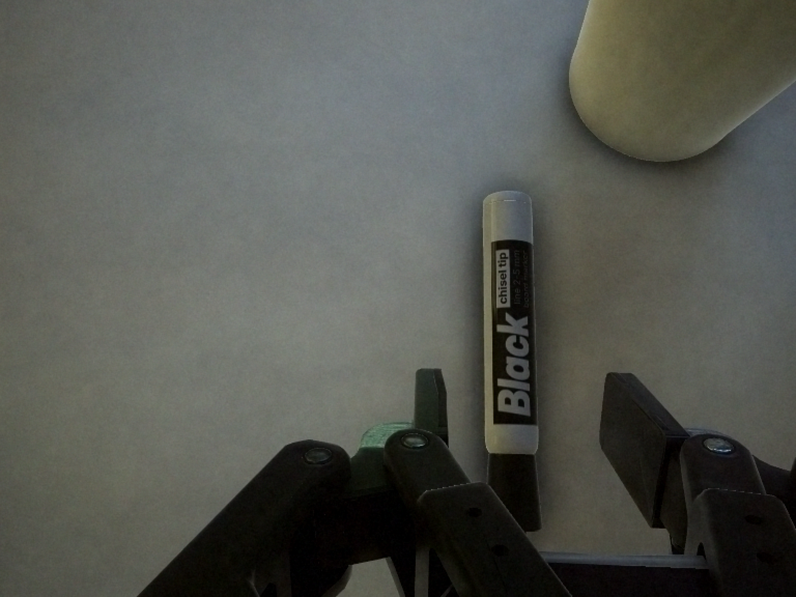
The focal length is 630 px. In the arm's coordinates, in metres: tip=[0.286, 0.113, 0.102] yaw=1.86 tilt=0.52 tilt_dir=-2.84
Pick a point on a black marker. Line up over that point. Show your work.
Black marker: at (511, 311)
Where the gripper would land: (500, 406)
Gap right in the picture ≈ 0.004 m
Gap up in the picture ≈ 0.032 m
Picture right, in the arm's axes = (cos(yaw), sin(yaw)) = (cos(1.86), sin(1.86)) = (-0.285, 0.958)
Picture up, in the arm's axes = (-sin(yaw), cos(yaw)) = (-0.958, -0.285)
Move = gap right · picture right + gap up · picture up = 0.004 · (-0.285, 0.958) + 0.032 · (-0.958, -0.285) = (-0.032, -0.005) m
New position = tip + move = (0.286, 0.113) + (-0.032, -0.005) = (0.254, 0.108) m
Distance to move = √((-0.032)² + (-0.005)²) = 0.032 m
Already lined up (within 0.02 m)? 0.032 ≥ 0.02, so no
